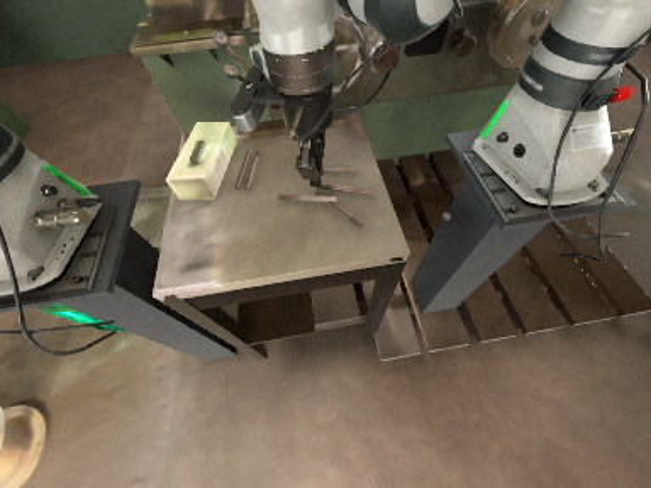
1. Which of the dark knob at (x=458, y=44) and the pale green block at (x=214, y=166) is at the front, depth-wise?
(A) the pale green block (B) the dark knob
A
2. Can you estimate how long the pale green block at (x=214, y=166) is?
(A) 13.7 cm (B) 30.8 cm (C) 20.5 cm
C
